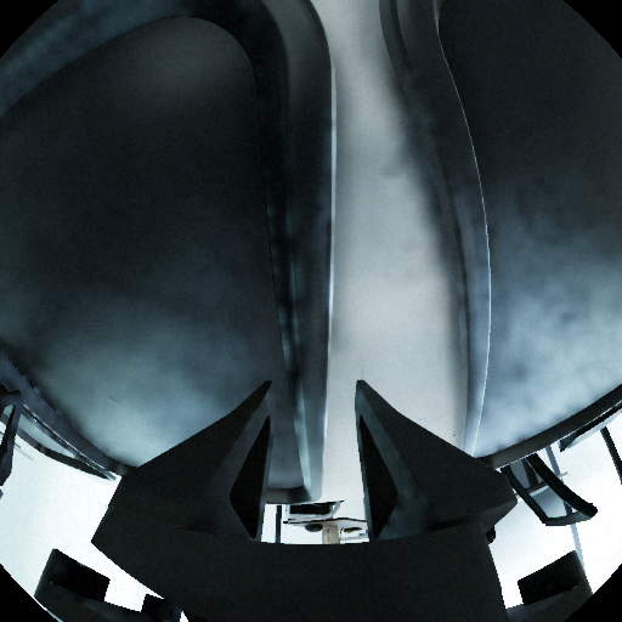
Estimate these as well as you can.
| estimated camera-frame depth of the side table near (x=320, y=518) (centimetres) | 84.6 |
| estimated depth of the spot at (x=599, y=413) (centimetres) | 19.0 |
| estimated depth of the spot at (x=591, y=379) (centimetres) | 15.8 |
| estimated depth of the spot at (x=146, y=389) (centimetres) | 14.4 |
